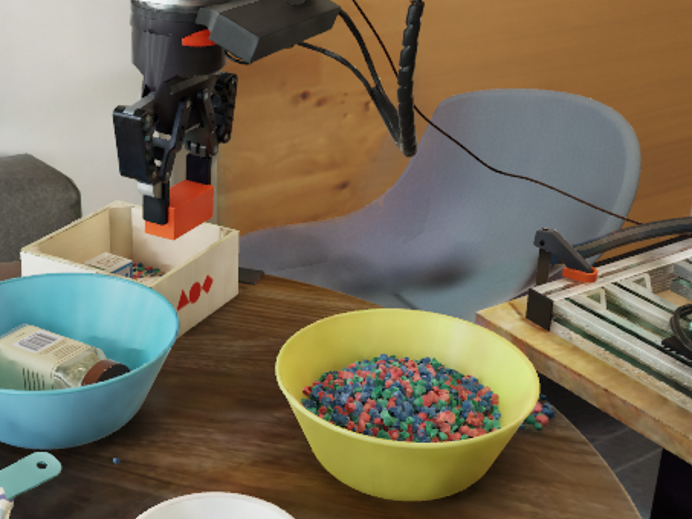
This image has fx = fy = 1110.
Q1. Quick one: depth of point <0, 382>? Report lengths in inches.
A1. Roughly 31.6 inches

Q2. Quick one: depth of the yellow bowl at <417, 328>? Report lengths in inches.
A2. Roughly 32.7 inches

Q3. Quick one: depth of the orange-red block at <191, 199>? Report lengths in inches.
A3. Roughly 35.2 inches

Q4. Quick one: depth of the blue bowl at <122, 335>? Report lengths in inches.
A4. Roughly 33.5 inches

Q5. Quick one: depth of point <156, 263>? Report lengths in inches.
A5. Roughly 40.0 inches

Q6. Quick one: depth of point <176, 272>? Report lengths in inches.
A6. Roughly 34.9 inches

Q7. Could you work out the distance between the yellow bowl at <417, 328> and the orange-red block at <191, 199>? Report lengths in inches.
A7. Roughly 8.4 inches

